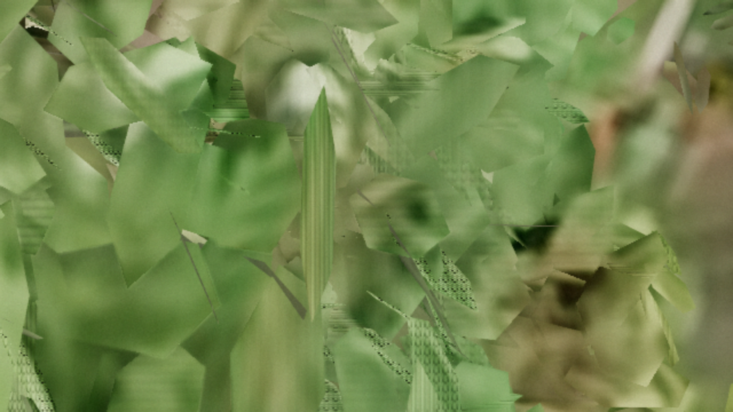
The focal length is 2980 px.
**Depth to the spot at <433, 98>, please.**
62.0 cm

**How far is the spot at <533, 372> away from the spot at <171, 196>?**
13.1 cm

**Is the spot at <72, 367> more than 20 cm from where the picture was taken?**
Yes

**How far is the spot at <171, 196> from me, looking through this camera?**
50.3 cm

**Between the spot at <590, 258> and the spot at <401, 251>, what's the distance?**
7.1 cm

